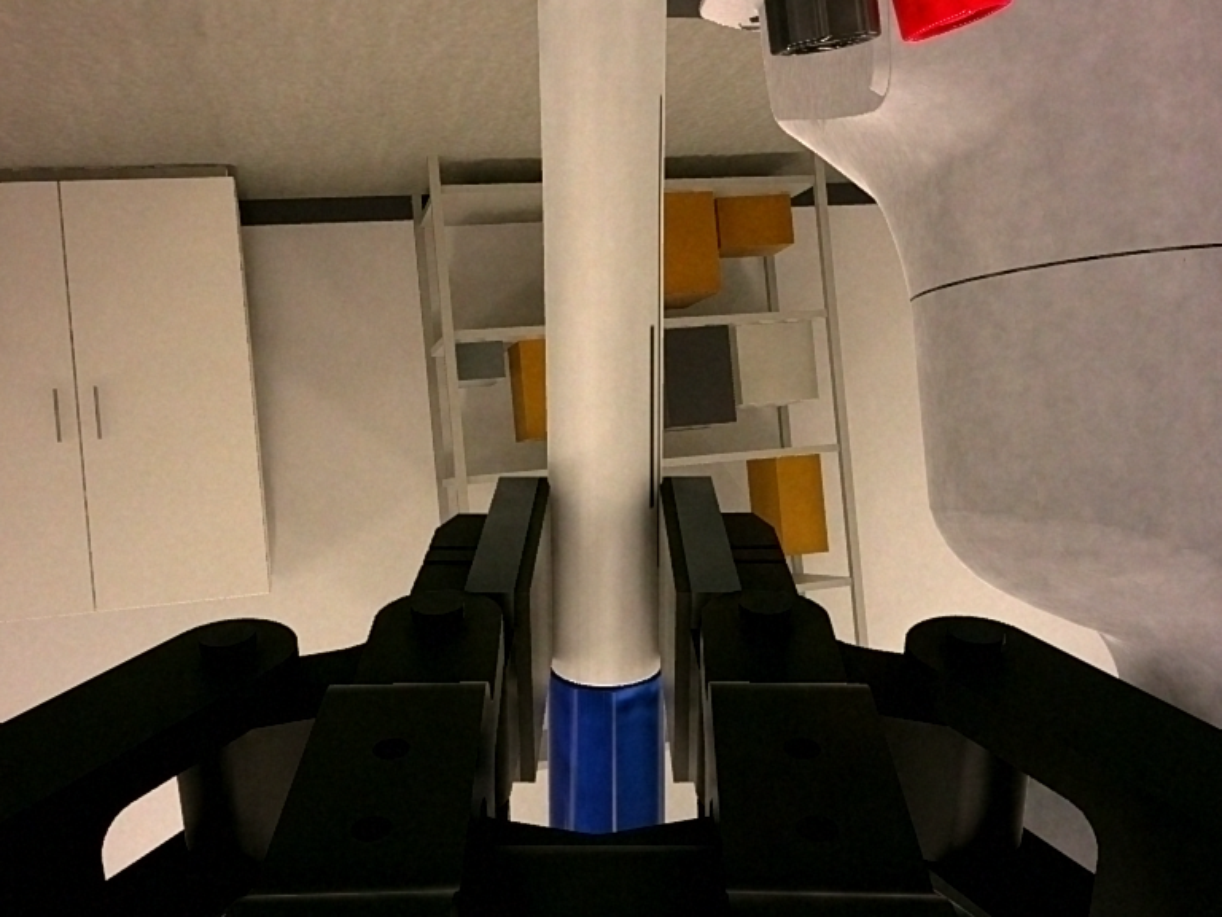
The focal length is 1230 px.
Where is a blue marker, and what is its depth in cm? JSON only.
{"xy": [624, 109], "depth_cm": 13.7}
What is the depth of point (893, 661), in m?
0.12
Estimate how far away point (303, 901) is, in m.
0.07
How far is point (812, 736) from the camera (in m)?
0.09
